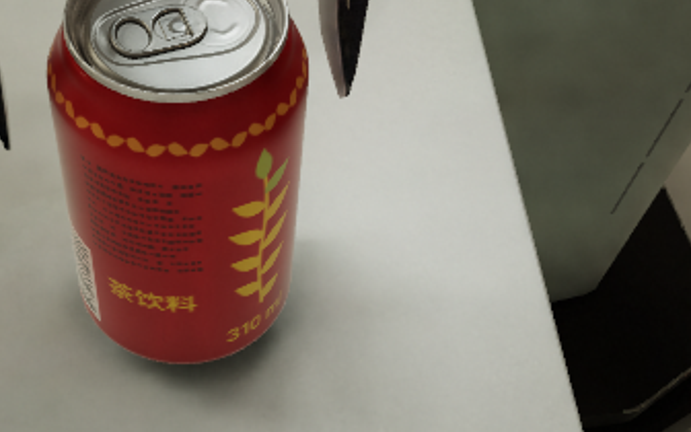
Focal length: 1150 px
**From where this photo was taken, how far away is pixel <221, 77>?**
26.5 cm

**Is the camera more than 10 cm away from pixel <241, 210>?**
Yes

**Pixel <504, 272> — depth?**
37.7 cm

